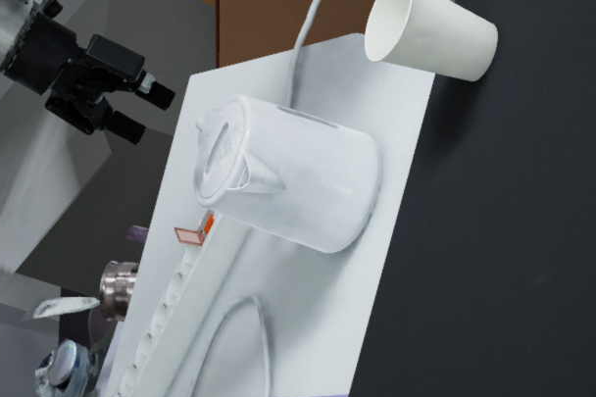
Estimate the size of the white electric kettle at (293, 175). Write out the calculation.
Actual size ≈ 19.9 cm
Edges: (198, 143), (374, 203)
Apparent size = √((374 − 198)² + (203 − 143)²) = 186 px
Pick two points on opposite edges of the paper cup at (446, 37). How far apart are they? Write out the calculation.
Actual size ≈ 13.0 cm
Edges: (367, 22), (495, 47)
Apparent size = √((495 − 367)² + (47 − 22)²) = 130 px
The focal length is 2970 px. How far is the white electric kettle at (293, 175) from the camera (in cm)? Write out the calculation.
Distance from the camera = focal length × actual size ÷ apparent size = 2970 × 19.9 ÷ 186 = 317.8 cm
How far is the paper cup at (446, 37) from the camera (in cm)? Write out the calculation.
Distance from the camera = focal length × actual size ÷ apparent size = 2970 × 13.0 ÷ 130 = 297.0 cm
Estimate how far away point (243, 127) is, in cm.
301.8
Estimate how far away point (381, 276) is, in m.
2.97
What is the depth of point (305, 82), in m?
3.33
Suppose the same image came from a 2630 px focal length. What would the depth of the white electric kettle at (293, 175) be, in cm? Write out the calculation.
Distance from the camera = focal length × actual size ÷ apparent size = 2630 × 19.9 ÷ 186 = 281.4 cm
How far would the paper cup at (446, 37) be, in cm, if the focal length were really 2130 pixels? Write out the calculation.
Distance from the camera = focal length × actual size ÷ apparent size = 2130 × 13.0 ÷ 130 = 213.0 cm
